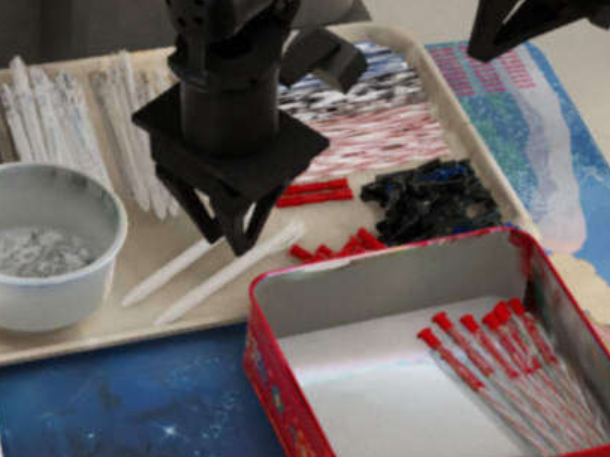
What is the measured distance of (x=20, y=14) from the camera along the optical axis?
2029 mm

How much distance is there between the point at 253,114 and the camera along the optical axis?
4.626 feet

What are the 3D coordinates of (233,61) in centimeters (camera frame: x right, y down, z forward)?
(-4.1, -9.6, 139.4)

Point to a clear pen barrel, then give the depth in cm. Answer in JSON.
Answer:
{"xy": [118, 76], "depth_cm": 164.2}

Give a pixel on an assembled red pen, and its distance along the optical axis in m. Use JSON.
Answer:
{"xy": [510, 374], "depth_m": 1.483}

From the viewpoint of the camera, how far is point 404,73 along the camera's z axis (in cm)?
170.6

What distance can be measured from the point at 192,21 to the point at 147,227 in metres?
0.252

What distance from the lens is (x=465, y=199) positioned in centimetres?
159.4

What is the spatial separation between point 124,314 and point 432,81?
12.50 inches

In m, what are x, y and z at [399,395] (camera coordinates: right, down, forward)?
(0.057, 0.101, 1.471)

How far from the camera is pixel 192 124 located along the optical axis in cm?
142.4

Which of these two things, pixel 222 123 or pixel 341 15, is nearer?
pixel 222 123

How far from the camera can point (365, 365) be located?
148.8 cm

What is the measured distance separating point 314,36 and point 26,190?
0.206 metres

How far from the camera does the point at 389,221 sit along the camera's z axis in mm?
1579

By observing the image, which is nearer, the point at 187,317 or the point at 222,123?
the point at 222,123

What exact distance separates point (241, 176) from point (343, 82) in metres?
0.107

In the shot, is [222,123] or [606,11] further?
[606,11]

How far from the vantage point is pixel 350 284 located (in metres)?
1.491
